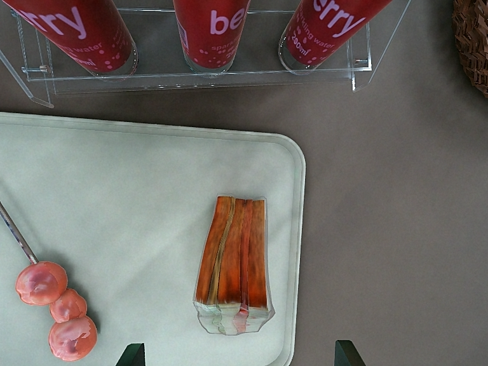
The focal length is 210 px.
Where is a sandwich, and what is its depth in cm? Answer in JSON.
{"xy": [222, 295], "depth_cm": 11.5}
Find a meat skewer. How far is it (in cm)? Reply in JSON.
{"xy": [51, 287], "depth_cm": 17.7}
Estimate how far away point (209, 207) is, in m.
0.219
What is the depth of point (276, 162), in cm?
22.8
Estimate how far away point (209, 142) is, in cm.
21.4
